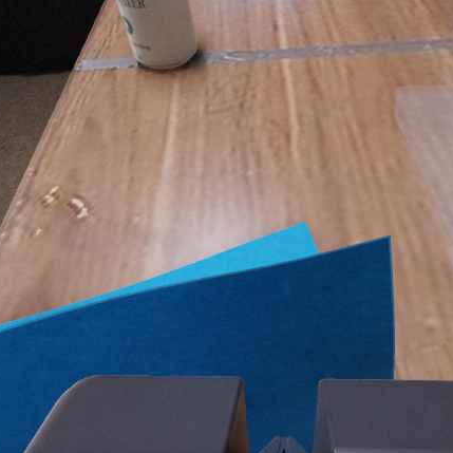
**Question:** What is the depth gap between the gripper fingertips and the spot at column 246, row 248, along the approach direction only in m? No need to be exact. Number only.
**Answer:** 0.14

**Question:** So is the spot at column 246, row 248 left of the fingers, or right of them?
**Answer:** left

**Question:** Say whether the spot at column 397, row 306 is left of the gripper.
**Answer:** No

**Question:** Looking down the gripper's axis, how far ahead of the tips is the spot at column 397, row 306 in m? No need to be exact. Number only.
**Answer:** 0.11

